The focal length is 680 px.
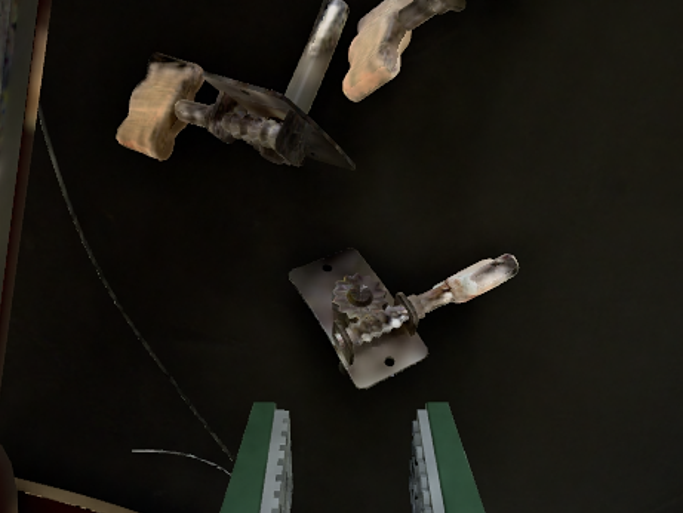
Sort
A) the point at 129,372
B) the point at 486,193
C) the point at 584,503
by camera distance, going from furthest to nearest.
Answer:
the point at 584,503 → the point at 129,372 → the point at 486,193

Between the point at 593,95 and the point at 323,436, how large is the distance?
0.118 m

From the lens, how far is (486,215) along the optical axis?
0.169m

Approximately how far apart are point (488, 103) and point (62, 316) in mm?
122

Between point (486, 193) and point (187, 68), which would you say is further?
point (486, 193)

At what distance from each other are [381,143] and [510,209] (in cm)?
3.7

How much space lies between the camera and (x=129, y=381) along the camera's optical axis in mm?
190

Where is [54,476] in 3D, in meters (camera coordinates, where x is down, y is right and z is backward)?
(0.067, -0.088, -0.204)

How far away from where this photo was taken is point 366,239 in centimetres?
17.1

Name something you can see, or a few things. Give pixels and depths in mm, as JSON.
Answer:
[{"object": "tuning peg", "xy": [351, 304], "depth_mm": 155}]

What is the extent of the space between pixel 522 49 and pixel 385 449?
0.118 metres

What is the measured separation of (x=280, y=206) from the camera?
0.168m

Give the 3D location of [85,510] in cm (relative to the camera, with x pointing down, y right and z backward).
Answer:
(7.4, -7.5, -19.5)

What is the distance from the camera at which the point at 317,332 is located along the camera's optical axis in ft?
0.601

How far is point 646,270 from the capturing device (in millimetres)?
175

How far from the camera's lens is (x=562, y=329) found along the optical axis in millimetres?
183

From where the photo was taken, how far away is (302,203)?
0.549 ft

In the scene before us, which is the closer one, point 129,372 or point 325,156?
point 325,156
